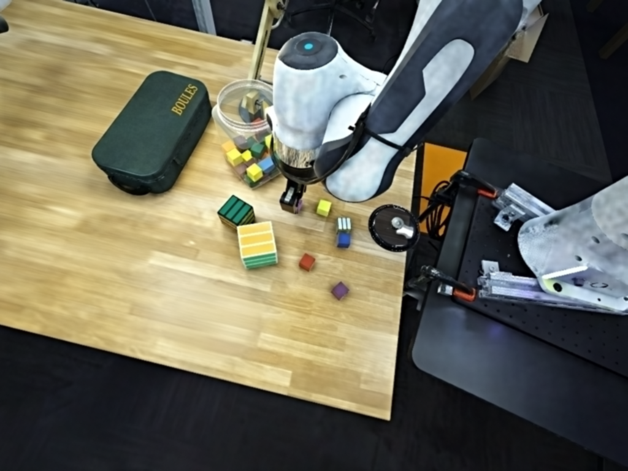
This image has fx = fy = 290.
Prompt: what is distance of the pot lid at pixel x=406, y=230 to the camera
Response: ~67.8 centimetres.

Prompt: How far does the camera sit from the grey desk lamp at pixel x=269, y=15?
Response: ~63.5 centimetres.

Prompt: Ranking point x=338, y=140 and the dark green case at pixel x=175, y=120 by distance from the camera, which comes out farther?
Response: The dark green case at pixel x=175, y=120.

